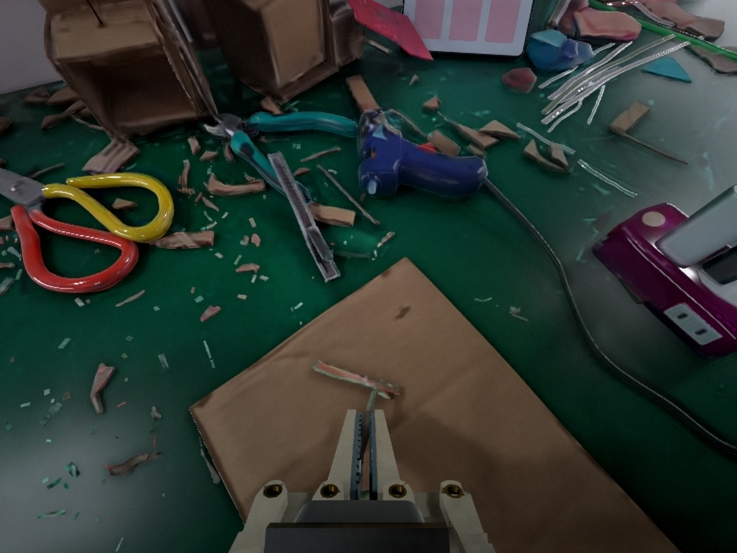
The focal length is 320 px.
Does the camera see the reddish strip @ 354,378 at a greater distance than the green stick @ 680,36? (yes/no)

No.

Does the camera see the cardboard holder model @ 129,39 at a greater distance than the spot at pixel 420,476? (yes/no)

Yes.

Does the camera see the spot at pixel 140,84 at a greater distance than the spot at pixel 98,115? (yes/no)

Yes.

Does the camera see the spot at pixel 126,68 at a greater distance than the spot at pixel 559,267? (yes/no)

Yes.

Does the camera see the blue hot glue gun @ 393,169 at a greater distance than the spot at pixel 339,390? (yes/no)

Yes.

